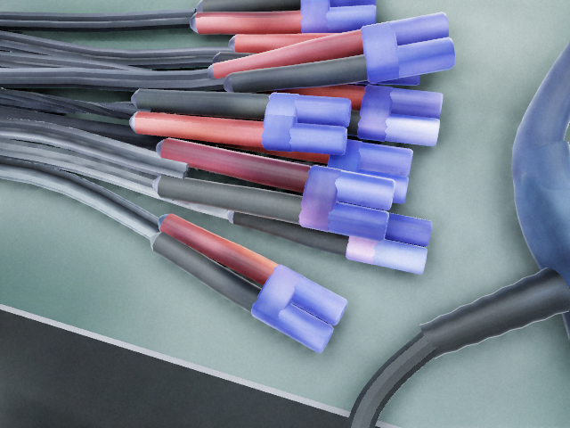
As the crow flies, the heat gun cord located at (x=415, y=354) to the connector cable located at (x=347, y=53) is 90mm.
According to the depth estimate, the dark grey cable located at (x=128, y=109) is 174mm from the camera.
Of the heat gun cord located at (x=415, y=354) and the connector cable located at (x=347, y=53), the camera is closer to the heat gun cord.
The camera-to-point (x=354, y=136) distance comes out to 176mm.
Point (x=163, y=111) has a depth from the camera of 174mm.
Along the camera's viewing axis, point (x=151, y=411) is 899mm out.
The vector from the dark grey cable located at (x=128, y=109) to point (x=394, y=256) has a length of 94mm.
